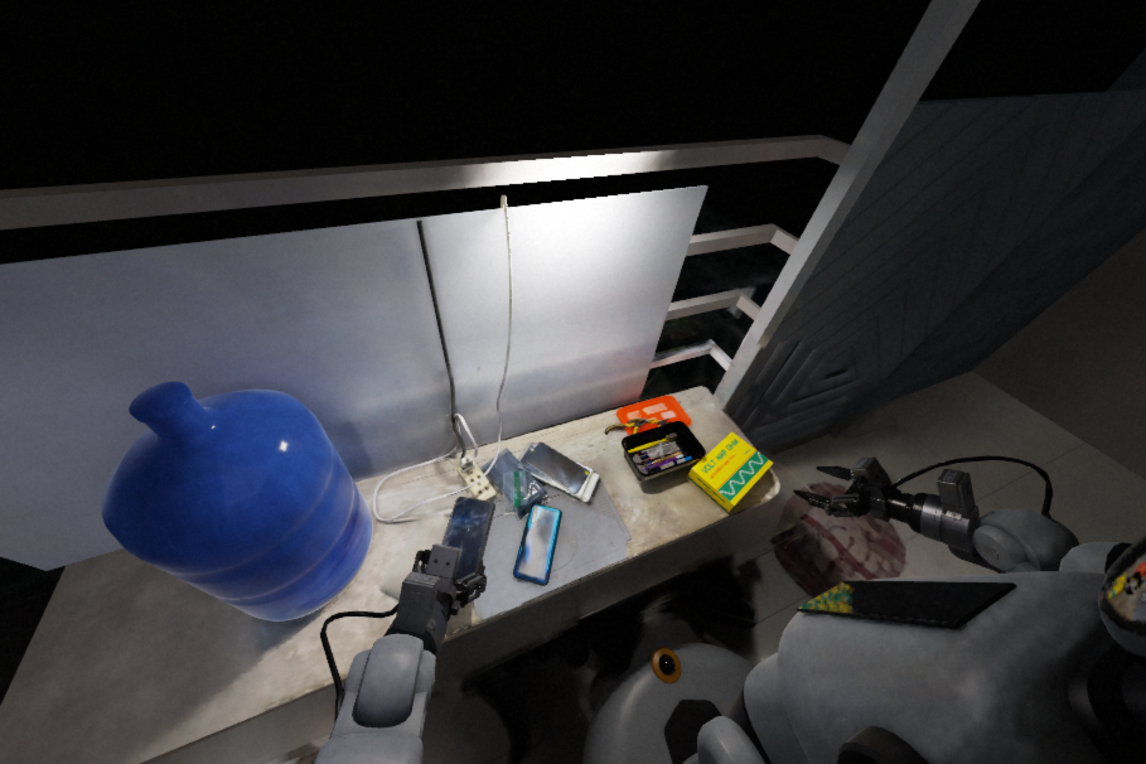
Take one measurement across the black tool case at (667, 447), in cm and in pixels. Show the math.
True span ≈ 19.6 cm
Opposite edges: (626, 461), (695, 438)
Apparent span = √((695 − 626)² + (461 − 438)²) = 73 px
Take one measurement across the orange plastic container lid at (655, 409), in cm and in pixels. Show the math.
True span ≈ 19.7 cm
Opposite edges: (619, 408), (685, 411)
Apparent span = √((685 − 619)² + (411 − 408)²) = 66 px
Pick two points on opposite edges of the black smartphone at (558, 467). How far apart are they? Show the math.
True span ≈ 14.9 cm
Opposite edges: (533, 451), (583, 483)
Apparent span = √((583 − 533)² + (483 − 451)²) = 59 px
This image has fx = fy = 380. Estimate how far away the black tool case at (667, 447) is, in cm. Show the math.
Depth = focal length × true span / apparent span = 380 × 19.6 / 73 = 102.0 cm
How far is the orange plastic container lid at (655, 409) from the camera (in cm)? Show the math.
Depth = focal length × true span / apparent span = 380 × 19.7 / 66 = 113.4 cm
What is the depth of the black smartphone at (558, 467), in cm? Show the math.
Depth = focal length × true span / apparent span = 380 × 14.9 / 59 = 96.0 cm
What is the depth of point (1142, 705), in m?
0.206
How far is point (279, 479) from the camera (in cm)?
52.0
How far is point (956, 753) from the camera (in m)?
0.226
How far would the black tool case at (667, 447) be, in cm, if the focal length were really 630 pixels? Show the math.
Depth = focal length × true span / apparent span = 630 × 19.6 / 73 = 169.2 cm
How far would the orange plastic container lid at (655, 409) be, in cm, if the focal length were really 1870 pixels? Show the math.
Depth = focal length × true span / apparent span = 1870 × 19.7 / 66 = 558.2 cm
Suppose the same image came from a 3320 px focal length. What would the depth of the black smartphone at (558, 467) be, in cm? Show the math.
Depth = focal length × true span / apparent span = 3320 × 14.9 / 59 = 838.4 cm
